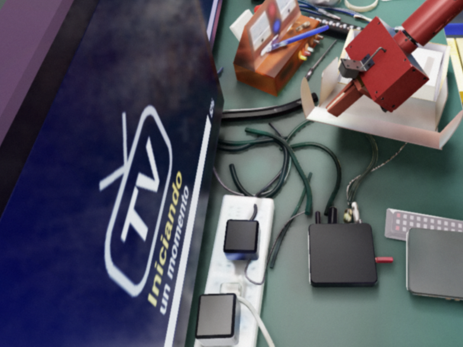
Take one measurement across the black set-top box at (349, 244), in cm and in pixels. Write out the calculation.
Physical size ≈ 10.8 cm
Endpoints: (308, 246), (373, 244)
Apparent size = √((373 − 308)² + (246 − 244)²) = 65 px
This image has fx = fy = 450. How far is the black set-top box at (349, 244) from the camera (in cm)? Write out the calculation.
Depth = focal length × physical size ÷ apparent size = 450 × 10.8 ÷ 65 = 74.8 cm
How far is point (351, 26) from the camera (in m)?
1.072
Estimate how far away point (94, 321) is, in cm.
37.8
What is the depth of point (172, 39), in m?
0.576
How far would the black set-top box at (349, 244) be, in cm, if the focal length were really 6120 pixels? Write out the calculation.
Depth = focal length × physical size ÷ apparent size = 6120 × 10.8 ÷ 65 = 1016.9 cm
